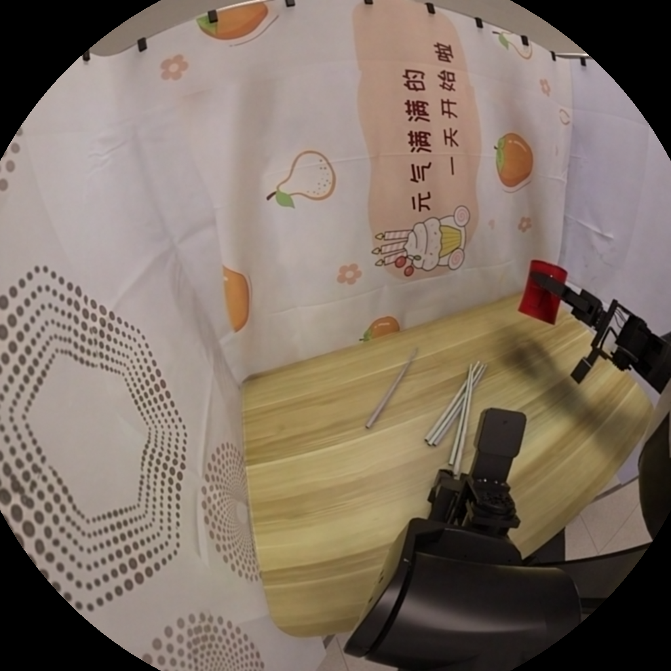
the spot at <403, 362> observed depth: 59.7 cm
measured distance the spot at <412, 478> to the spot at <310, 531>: 20.0 cm
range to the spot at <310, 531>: 35.3 cm
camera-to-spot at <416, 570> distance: 8.7 cm
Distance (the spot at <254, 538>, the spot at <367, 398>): 36.7 cm
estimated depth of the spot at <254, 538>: 34.8 cm
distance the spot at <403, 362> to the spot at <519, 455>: 33.8 cm
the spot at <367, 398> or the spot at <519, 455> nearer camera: The spot at <519, 455>
